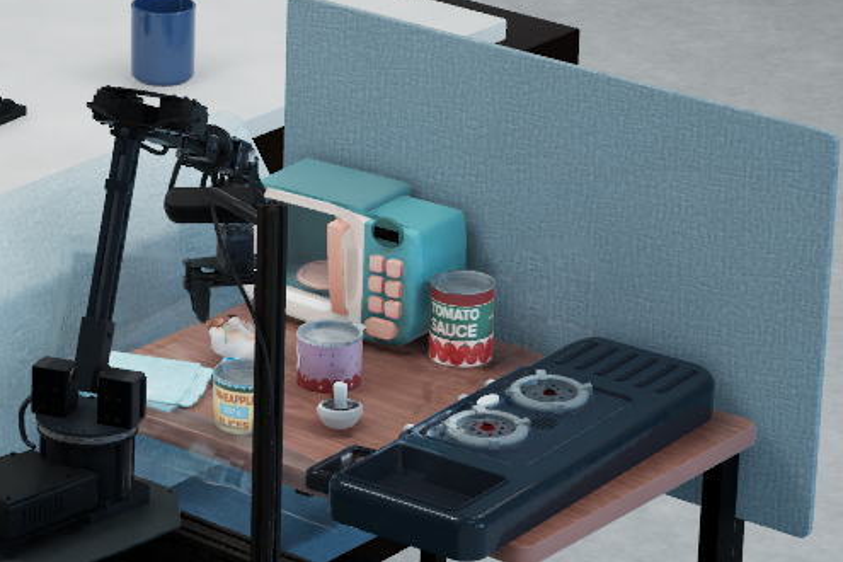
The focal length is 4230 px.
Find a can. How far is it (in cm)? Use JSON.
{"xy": [455, 298], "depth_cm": 430.3}
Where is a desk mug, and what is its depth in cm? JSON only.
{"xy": [167, 22], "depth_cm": 515.2}
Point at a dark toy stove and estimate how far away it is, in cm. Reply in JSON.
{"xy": [460, 453], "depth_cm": 402.3}
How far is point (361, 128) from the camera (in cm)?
445.9
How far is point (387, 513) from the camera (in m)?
3.932
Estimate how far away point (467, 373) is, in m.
4.318
